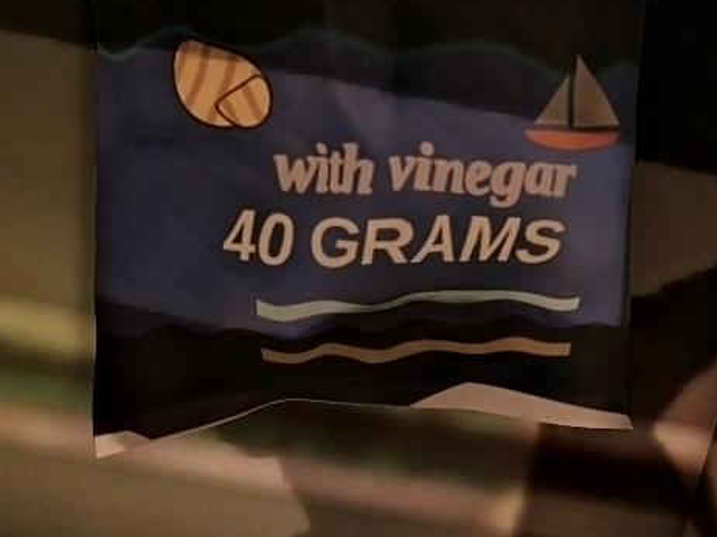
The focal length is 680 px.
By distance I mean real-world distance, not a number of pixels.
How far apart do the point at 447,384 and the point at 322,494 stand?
0.212ft

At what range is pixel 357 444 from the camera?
212mm

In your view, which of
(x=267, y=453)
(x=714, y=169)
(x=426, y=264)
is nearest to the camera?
(x=426, y=264)

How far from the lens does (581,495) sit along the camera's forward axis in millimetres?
213

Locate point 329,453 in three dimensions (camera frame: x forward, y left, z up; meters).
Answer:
(0.213, 0.009, -0.057)

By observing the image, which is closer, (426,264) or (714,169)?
(426,264)

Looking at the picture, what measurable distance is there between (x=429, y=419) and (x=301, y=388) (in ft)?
0.152

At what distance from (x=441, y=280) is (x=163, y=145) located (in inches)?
2.80

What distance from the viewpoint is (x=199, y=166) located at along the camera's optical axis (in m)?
0.155

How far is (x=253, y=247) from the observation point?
0.160 meters

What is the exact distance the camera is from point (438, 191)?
0.148m

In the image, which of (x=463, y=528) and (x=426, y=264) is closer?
(x=426, y=264)

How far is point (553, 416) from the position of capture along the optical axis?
17.5cm

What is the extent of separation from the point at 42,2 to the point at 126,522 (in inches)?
6.14

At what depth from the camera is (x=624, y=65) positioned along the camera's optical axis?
0.143 m

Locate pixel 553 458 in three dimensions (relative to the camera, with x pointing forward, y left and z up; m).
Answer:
(0.211, -0.060, -0.058)

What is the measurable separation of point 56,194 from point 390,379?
108 millimetres

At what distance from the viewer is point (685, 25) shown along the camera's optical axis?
181 mm

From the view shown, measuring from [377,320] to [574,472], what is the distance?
9.1 cm

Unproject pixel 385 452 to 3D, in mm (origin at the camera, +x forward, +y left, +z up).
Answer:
(212, -8, -56)

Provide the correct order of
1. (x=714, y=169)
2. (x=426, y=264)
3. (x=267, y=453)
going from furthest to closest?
(x=267, y=453) → (x=714, y=169) → (x=426, y=264)

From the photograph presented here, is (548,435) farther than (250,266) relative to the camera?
Yes

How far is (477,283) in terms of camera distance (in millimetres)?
160
